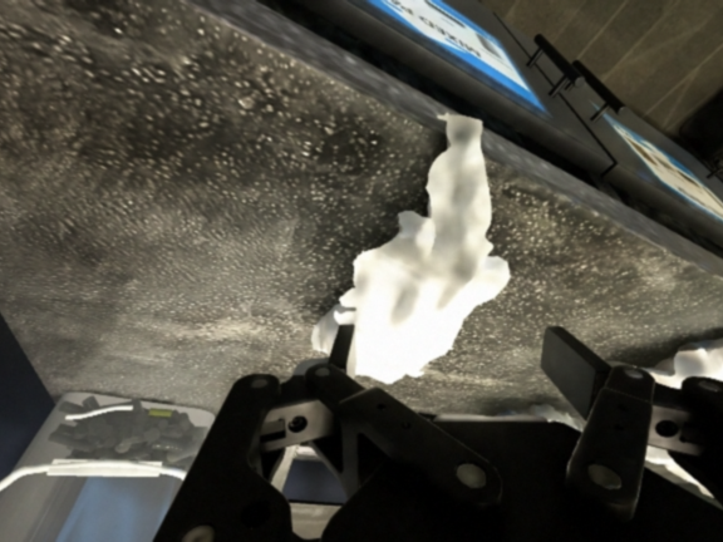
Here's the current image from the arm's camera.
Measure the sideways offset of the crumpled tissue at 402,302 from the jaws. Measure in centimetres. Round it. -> 2 centimetres to the left
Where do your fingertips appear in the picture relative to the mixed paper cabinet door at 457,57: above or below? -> Below
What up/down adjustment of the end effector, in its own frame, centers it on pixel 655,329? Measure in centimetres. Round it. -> 4 centimetres down
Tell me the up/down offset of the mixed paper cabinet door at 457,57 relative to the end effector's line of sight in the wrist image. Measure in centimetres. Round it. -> 18 centimetres up
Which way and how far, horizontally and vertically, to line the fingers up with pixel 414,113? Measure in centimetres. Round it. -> 2 centimetres to the left, 10 centimetres up
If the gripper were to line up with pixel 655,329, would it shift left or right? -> Right
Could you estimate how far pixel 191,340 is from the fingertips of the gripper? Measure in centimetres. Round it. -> 22 centimetres
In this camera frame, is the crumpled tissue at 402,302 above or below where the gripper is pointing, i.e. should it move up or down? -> Up
